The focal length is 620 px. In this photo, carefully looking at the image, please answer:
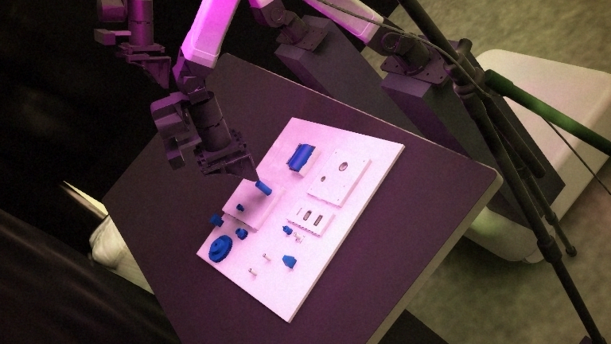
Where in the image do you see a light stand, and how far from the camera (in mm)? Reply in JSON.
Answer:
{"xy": [504, 141], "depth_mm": 1129}

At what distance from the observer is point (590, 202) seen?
1720mm

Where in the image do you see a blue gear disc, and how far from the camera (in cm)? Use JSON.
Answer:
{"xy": [215, 252], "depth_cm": 131.8}

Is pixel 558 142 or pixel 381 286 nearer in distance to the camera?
pixel 381 286

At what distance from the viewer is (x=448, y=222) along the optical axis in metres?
0.990

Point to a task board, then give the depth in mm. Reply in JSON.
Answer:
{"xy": [340, 176], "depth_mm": 1208}

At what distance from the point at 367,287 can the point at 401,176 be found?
219mm

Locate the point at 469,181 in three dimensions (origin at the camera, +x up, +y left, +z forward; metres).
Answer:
(-0.015, -0.266, 1.010)

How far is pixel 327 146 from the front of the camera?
1307 mm

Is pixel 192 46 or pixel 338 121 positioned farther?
pixel 338 121

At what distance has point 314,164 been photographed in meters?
1.300

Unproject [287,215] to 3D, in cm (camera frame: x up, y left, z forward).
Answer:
(-8.7, 3.6, 124.6)

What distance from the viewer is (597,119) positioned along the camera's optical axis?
1589mm

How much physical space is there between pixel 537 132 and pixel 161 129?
1.024 metres

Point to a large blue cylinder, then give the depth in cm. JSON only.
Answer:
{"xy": [294, 163], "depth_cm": 129.0}

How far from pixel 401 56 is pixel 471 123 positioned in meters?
0.215

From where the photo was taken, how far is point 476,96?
948 mm

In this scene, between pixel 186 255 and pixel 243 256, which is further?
pixel 186 255

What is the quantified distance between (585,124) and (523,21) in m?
0.860

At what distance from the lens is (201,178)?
1591mm

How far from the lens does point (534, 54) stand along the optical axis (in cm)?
218.5
